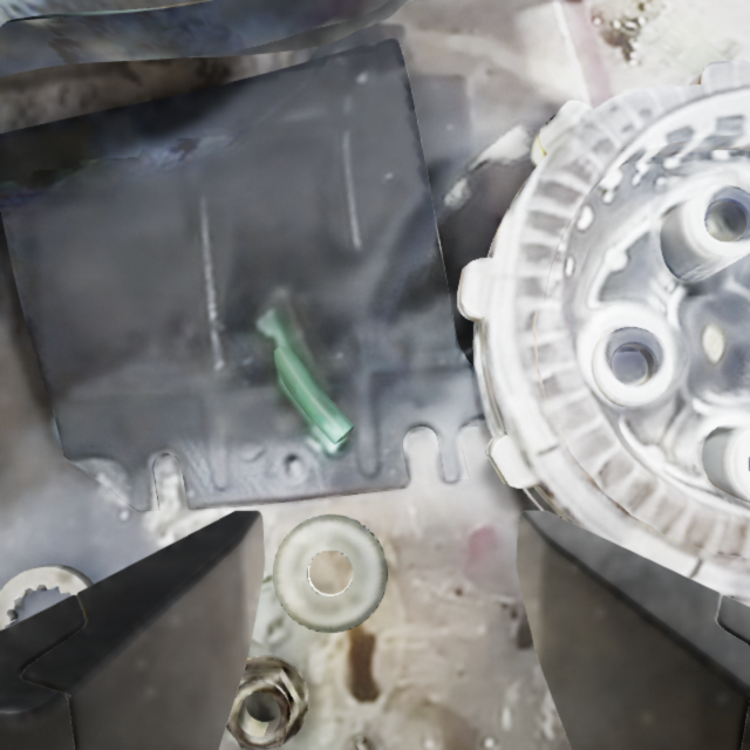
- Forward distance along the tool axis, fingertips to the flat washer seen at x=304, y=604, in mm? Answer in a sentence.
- Only counting the approach direction, the flat washer seen at x=304, y=604 is forward of the fingertip plane by 49 mm.
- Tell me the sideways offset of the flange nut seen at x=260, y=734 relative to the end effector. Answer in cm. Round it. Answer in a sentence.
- Compared with the fingertips, the flange nut seen at x=260, y=734 sits off to the side by 3 cm to the left.
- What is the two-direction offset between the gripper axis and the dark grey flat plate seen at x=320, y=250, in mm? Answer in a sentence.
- The sideways and vertical offset from the gripper's axis to the dark grey flat plate seen at x=320, y=250 is 16 mm to the left and 43 mm up.
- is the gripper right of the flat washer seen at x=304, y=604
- yep
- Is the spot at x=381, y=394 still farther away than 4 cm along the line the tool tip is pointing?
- yep
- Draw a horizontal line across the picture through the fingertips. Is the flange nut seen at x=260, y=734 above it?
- Nope.
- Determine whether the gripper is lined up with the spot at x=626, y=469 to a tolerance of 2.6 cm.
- nope
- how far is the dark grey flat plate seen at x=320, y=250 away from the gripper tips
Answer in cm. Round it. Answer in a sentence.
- Measured from the fingertips, the dark grey flat plate seen at x=320, y=250 is 8 cm away.
